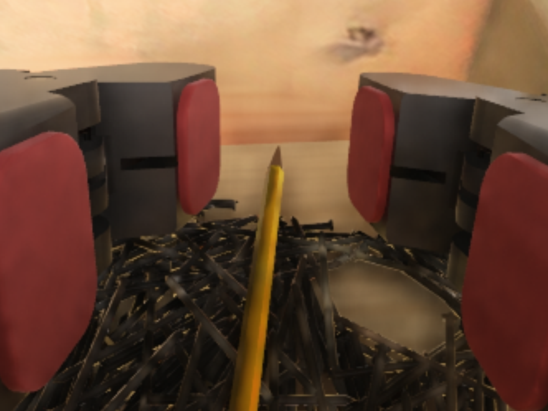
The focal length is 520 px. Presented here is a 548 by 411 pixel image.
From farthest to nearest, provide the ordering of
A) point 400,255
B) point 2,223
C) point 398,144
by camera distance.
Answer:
point 400,255
point 398,144
point 2,223

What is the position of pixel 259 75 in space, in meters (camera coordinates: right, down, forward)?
(-0.005, -0.050, 0.199)

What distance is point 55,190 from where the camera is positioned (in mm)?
75

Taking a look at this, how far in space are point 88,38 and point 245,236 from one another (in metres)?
0.088

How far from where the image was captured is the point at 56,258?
0.252ft

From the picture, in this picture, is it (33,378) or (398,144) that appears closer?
(33,378)

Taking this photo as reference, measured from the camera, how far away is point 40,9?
17.4 cm

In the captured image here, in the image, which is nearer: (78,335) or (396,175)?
(78,335)

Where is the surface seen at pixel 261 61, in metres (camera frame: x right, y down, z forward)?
(-0.004, -0.054, 0.196)

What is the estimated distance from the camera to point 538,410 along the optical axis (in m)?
0.069

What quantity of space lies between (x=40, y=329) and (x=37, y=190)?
0.019m

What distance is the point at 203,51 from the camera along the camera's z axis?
7.49 inches

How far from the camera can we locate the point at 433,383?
129mm

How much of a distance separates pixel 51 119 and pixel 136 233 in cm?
5.6

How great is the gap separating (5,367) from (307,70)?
0.519 feet

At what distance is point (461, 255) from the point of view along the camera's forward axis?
0.112 metres

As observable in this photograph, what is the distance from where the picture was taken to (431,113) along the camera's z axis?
118mm
